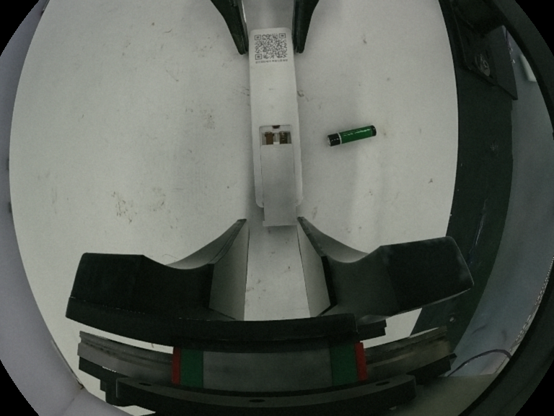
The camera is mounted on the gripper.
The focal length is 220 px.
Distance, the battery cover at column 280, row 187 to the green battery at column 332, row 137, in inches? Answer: Looks like 2.3 inches.
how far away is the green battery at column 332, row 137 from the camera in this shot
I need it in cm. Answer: Its depth is about 16.4 centimeters.
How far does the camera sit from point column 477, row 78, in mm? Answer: Somewhere near 148 millimeters.
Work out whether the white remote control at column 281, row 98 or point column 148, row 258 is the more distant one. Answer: That would be the white remote control at column 281, row 98.
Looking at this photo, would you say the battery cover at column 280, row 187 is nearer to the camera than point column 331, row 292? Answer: no
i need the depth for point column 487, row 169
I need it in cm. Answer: About 17.4 centimeters from the camera.
